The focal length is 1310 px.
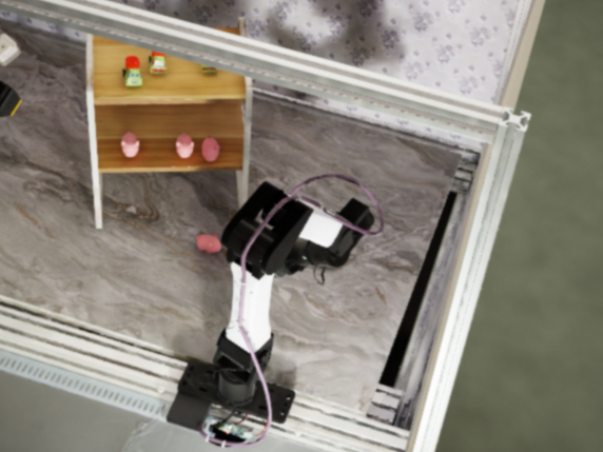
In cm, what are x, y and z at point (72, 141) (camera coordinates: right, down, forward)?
(-47.3, -17.4, 271.3)

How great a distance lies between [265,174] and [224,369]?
58.0 centimetres

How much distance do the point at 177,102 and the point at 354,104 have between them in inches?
38.14

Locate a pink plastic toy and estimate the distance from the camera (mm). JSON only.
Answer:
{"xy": [216, 247], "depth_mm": 2529}

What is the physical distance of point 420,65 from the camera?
2.689 metres

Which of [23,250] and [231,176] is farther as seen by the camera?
[231,176]

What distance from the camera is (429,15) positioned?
2592 millimetres

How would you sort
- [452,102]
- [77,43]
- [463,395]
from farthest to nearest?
[463,395] → [77,43] → [452,102]

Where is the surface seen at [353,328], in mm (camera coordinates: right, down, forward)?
(97, 191, 2445)

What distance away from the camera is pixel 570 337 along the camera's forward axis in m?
3.468

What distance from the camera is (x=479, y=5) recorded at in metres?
2.540

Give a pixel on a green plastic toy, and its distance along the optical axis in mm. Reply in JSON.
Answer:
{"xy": [132, 78], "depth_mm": 2335}

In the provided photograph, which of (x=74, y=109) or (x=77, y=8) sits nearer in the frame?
(x=77, y=8)

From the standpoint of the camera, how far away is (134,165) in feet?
8.058

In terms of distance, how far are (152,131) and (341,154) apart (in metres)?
0.436

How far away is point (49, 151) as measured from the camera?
8.825ft

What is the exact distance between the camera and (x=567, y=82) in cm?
415.9

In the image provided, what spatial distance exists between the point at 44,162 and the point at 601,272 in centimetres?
168.1

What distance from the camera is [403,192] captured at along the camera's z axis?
2691mm
